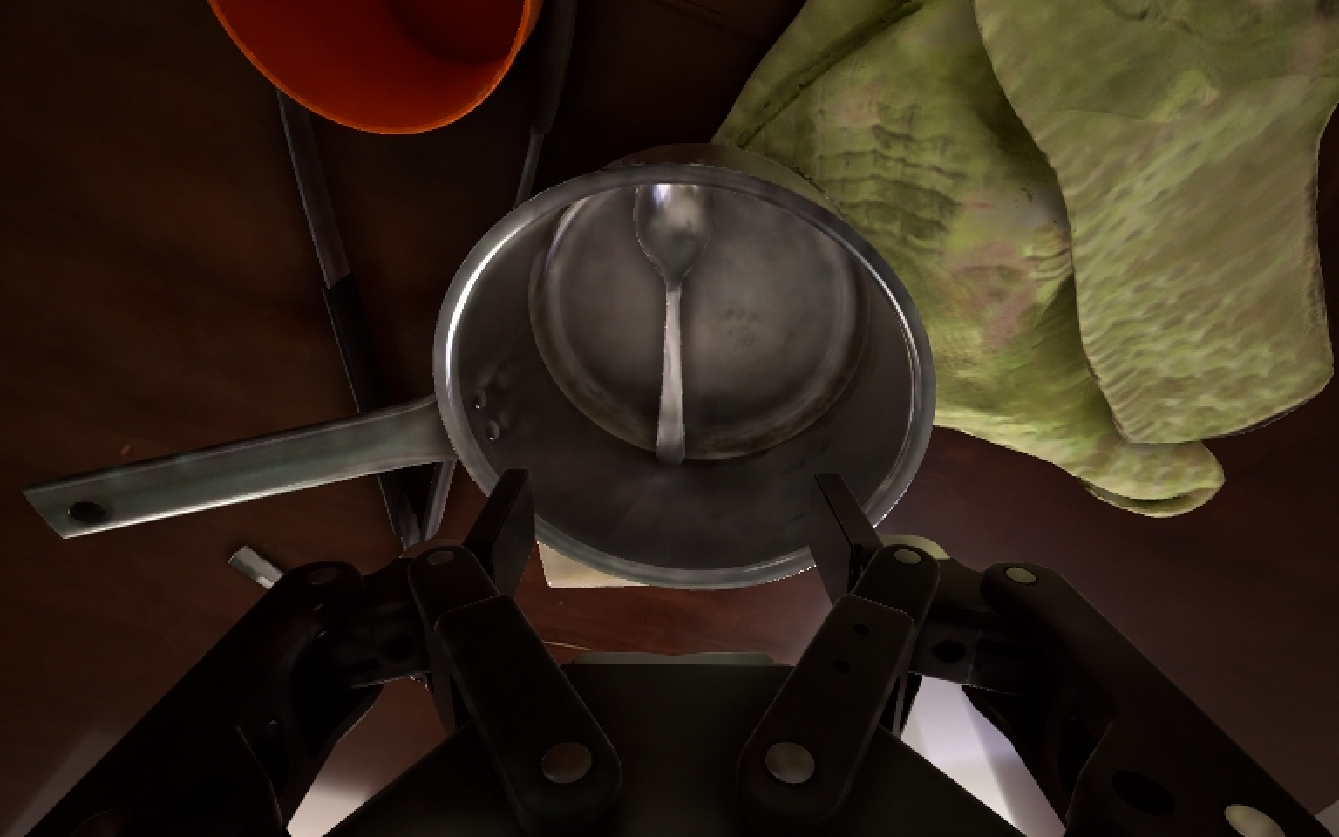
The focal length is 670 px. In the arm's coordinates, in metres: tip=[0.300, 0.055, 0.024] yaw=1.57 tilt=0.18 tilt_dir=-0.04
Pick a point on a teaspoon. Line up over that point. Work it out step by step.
Teaspoon: at (682, 222)
Where the gripper would land: (673, 333)
Offset right in the image ≈ 0.003 m
Offset up in the image ≈ 0.041 m
Image right, in the arm's axes = (cos(yaw), sin(yaw)) = (cos(1.57), sin(1.57)) = (0.001, 1.000)
Image up, in the arm's axes = (-sin(yaw), cos(yaw)) = (-1.000, 0.001)
Move = offset right * image right + offset up * image up = 0.003 * (0.001, 1.000) + 0.041 * (-1.000, 0.001) = (-0.041, 0.003) m
New position = tip + move = (0.300, 0.055) + (-0.041, 0.003) = (0.259, 0.058) m
Length of the move = sqrt((-0.041)^2 + 0.003^2) = 0.041 m
Already lined up (within 0.02 m)? 0.041 >= 0.02, so no
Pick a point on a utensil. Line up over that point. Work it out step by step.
Utensil: at (335, 285)
Where the gripper would land: (673, 333)
Offset right in the image ≈ -0.133 m
Offset up in the image ≈ 0.016 m
Image right, in the arm's axes = (cos(yaw), sin(yaw)) = (cos(1.57), sin(1.57)) = (0.001, 1.000)
Image up, in the arm's axes = (-sin(yaw), cos(yaw)) = (-1.000, 0.001)
Move = offset right * image right + offset up * image up = -0.133 * (0.001, 1.000) + 0.016 * (-1.000, 0.001) = (-0.016, -0.133) m
New position = tip + move = (0.300, 0.055) + (-0.016, -0.133) = (0.284, -0.078) m
Length of the move = sqrt((-0.016)^2 + (-0.133)^2) = 0.134 m
Already lined up (within 0.02 m)? 0.134 >= 0.02, so no
